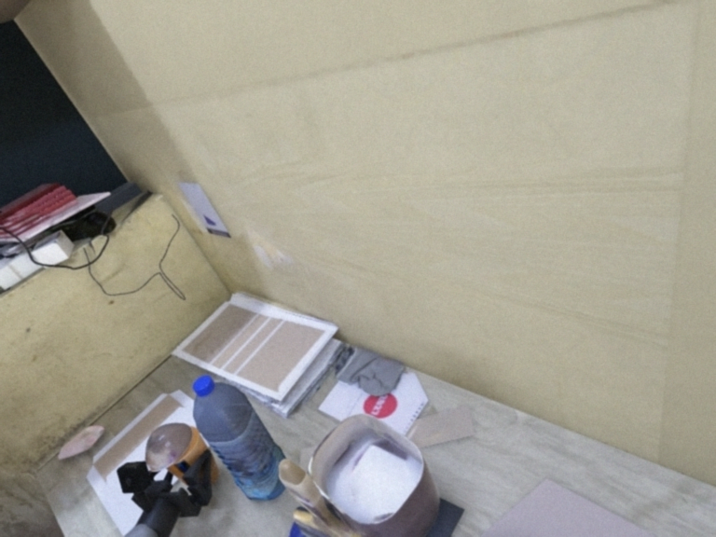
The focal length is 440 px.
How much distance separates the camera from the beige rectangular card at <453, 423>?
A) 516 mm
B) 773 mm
B
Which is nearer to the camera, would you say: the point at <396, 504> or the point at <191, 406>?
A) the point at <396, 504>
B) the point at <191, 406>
A
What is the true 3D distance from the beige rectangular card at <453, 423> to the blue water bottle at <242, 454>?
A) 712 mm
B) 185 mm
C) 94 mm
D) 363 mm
D
